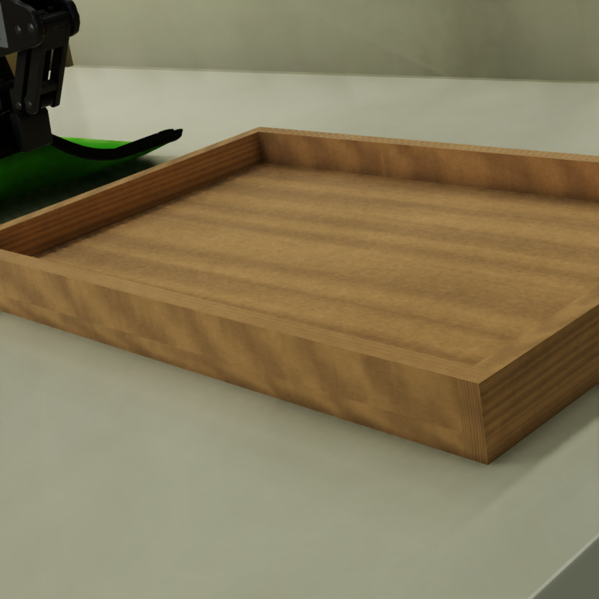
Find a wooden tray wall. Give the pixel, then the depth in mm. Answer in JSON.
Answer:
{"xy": [264, 341], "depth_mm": 381}

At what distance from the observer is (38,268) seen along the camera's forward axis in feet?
1.546

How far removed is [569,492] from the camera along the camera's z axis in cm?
30.9

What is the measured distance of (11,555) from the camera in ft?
1.061

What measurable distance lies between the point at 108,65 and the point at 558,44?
0.469 metres

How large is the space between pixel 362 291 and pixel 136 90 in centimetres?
53.6

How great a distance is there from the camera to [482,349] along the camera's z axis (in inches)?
14.90

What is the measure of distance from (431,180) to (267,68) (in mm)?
395

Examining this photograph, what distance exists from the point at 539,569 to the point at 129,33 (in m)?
0.822

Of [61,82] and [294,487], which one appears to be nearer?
[294,487]

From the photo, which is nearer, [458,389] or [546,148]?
[458,389]

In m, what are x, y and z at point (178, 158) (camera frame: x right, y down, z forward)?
(-0.061, -0.071, 0.602)

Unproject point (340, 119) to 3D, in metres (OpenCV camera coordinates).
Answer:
(0.025, -0.110, 0.733)

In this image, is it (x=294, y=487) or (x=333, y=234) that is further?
(x=333, y=234)

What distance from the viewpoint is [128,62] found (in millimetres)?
1039

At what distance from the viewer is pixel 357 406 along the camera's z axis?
36.0 cm

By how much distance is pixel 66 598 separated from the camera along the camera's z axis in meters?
0.300

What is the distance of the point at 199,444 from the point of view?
36.6 centimetres
